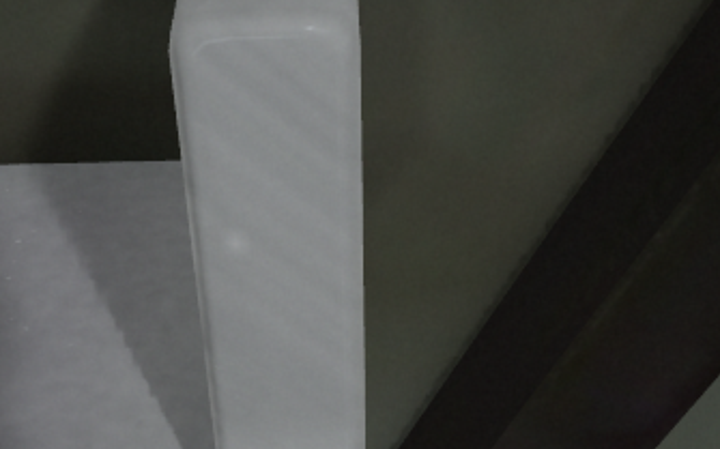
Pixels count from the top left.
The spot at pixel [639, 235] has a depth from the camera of 21 cm.
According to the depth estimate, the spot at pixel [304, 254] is 13 cm from the camera.
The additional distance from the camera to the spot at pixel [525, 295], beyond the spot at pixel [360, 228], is 11 cm.
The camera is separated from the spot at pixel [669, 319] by 21 cm.
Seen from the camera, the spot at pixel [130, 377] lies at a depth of 18 cm.
